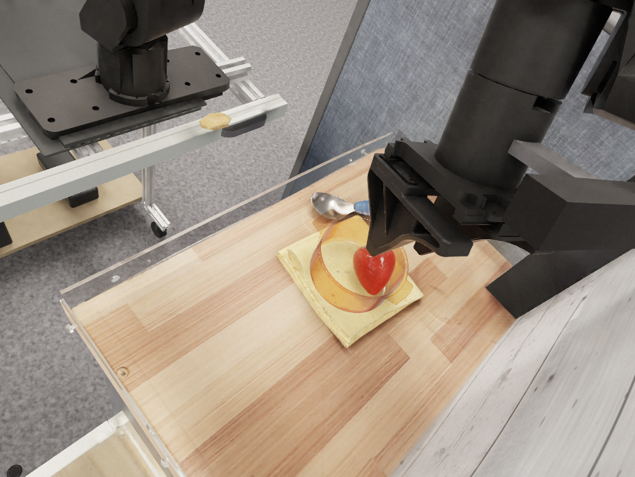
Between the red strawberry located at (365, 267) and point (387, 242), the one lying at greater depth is the red strawberry located at (365, 267).
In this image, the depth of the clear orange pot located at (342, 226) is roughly 42.0 cm.
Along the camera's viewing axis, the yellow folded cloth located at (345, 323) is 39.2 cm out.
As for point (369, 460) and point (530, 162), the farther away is point (369, 460).
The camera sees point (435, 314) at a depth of 43.9 cm.
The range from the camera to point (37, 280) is 92.9 cm.
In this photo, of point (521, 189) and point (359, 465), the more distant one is point (359, 465).
